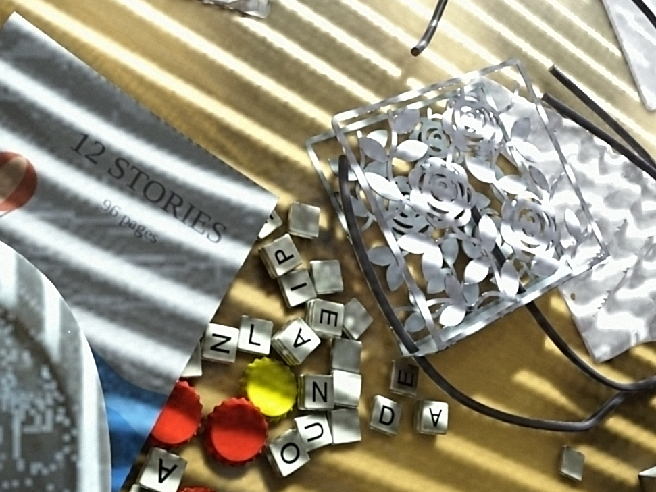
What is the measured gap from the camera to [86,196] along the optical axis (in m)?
0.324

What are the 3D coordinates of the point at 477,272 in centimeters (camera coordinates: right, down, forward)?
(8.7, 1.6, 41.4)

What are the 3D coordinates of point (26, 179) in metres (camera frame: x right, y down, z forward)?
(-0.136, -0.030, 0.312)

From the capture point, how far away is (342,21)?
460 millimetres

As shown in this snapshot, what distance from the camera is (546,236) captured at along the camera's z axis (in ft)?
1.460

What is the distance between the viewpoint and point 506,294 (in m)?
0.420

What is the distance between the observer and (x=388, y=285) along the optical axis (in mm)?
425

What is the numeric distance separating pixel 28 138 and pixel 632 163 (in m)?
0.442

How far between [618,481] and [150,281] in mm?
360

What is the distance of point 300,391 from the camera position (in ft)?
1.250

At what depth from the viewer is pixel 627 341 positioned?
52.1cm

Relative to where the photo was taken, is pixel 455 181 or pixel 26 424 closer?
pixel 26 424

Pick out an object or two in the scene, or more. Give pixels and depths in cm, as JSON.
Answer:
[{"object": "yellow bottle cap", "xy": [272, 390], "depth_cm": 37.0}, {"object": "white openwork container", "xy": [552, 272], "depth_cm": 44.1}]

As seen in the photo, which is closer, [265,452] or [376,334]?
[265,452]

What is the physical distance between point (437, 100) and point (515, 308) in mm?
150

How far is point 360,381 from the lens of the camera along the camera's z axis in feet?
1.314

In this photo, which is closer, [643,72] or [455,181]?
[455,181]

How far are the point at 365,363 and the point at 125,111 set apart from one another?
19.3cm
